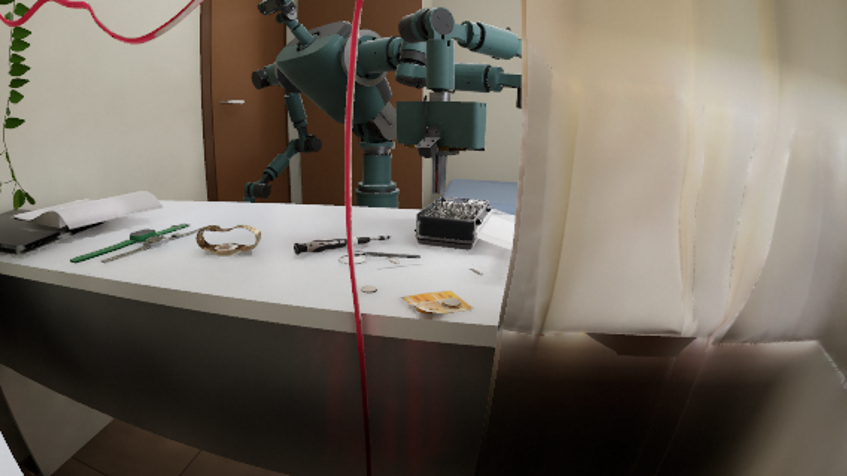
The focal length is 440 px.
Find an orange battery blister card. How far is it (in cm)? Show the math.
Position in the image: (434, 300)
Opposite edges: (407, 302), (464, 302)
Apparent size = 464 - 407 = 57 px
Actual size ≈ 6.4 cm
Depth = focal length · actual size / apparent size = 440 · 6.4 / 57 = 49.4 cm
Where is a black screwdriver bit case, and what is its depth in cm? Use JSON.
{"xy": [458, 227], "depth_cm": 64.9}
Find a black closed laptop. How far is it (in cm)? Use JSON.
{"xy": [2, 236], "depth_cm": 68.3}
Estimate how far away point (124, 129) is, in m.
1.350
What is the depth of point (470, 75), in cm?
88.7
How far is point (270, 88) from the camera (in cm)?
235.1
